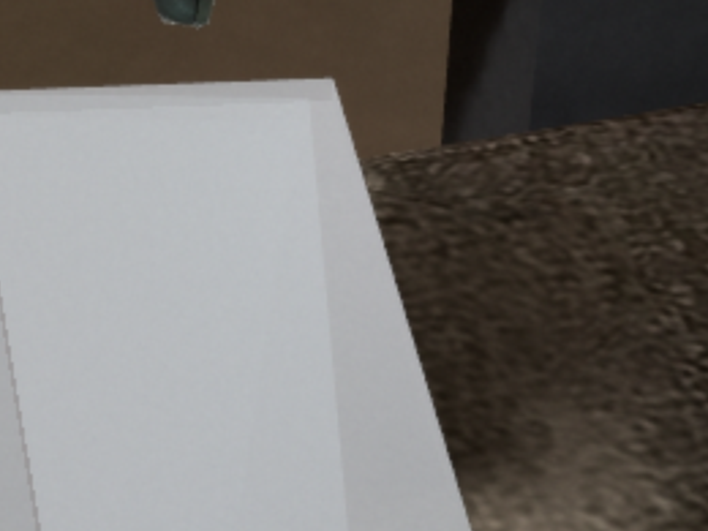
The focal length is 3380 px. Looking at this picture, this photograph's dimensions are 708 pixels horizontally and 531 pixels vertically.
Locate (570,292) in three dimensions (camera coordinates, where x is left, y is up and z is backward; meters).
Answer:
(-0.025, -0.003, -0.389)

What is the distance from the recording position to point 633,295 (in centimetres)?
38.9

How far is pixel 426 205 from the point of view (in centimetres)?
40.1

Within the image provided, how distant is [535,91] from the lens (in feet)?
1.904

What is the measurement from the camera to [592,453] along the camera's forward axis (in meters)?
0.368

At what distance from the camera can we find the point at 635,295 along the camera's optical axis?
389 mm

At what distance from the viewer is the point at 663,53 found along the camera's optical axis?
0.584m

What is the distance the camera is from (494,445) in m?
0.368

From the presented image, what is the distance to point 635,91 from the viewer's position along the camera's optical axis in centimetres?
58.7

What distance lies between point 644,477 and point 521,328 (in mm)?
28

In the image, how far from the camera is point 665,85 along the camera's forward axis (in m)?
0.589

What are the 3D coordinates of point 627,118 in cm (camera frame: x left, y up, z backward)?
(-3.4, 1.8, -41.7)

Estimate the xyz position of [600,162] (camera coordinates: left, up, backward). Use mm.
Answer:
(-30, 13, -409)
